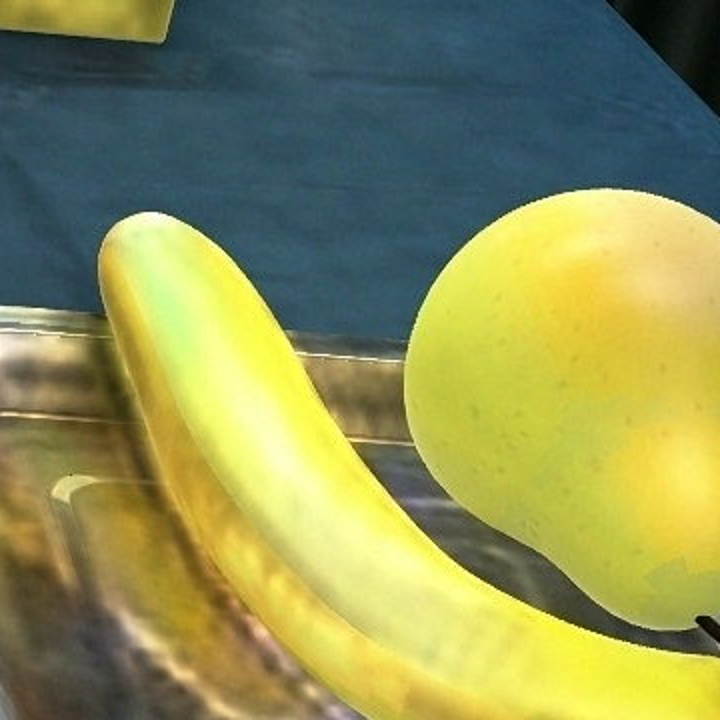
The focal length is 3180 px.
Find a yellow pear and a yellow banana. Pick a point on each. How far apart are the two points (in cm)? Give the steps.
Yellow pear: pixel (607, 333), depth ≈ 60.4 cm
Yellow banana: pixel (241, 387), depth ≈ 61.0 cm
Gap in the image plane ≈ 7.0 cm
Depth gap = 61.0 − 60.4 = 0.6 cm
Total distance = √(gap in the image plane² + depth gap²) = √(7.0² + 0.6²) = 7.0 cm
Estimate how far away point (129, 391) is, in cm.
65.4
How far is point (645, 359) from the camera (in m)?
0.604
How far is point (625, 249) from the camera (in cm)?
60.9
